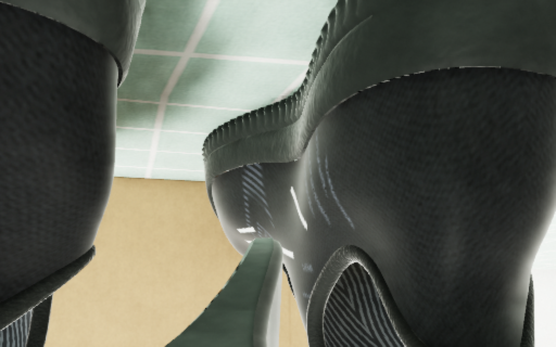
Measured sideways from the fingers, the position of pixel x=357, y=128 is 3 centimetres to the left.
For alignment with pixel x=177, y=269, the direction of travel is left.
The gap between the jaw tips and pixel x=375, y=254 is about 6 centimetres.
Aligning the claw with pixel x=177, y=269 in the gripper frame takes 11 centimetres to the left and 15 centimetres down.
